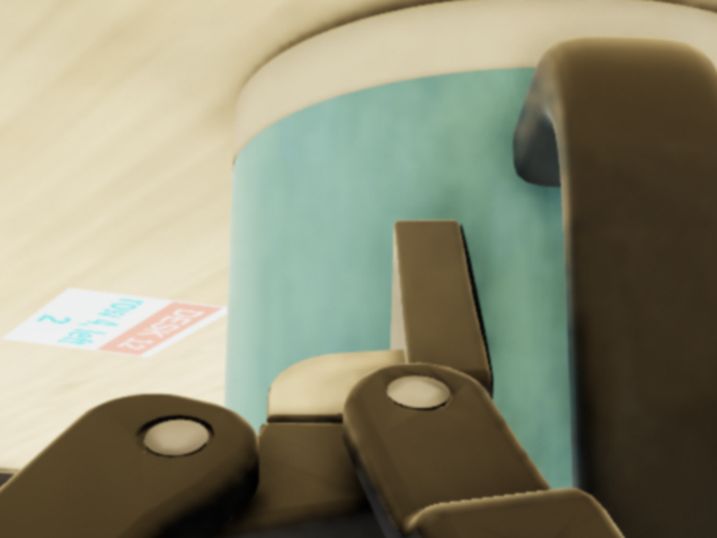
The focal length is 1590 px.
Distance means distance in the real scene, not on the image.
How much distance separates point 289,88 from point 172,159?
0.173 feet

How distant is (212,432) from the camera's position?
0.389ft

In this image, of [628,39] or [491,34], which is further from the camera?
[491,34]

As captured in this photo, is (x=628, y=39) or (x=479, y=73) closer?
(x=628, y=39)

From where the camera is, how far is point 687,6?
202 mm

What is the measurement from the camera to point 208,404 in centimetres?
12.2

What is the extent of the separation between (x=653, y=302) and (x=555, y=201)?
0.044m

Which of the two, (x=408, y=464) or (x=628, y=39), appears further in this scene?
(x=628, y=39)

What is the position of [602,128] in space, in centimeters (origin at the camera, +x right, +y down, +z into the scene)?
(2.4, -1.4, 15.3)

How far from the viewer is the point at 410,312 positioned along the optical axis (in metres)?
0.143

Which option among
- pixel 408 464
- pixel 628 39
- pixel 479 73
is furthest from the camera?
pixel 479 73

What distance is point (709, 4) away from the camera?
202mm

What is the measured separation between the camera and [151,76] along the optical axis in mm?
228

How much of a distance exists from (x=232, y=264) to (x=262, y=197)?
1.4 centimetres

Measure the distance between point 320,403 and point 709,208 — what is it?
4.3cm

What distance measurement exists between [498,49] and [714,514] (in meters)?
0.074

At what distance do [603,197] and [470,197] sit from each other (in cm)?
4.2

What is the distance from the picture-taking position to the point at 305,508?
118mm

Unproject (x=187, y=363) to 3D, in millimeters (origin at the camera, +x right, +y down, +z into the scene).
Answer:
(-43, 24, 405)

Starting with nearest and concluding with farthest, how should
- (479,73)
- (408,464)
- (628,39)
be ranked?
(408,464) < (628,39) < (479,73)

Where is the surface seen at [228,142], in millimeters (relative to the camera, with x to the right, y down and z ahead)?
(-20, -20, 253)

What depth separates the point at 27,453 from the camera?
0.536 m

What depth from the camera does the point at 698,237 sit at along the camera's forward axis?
0.489 feet
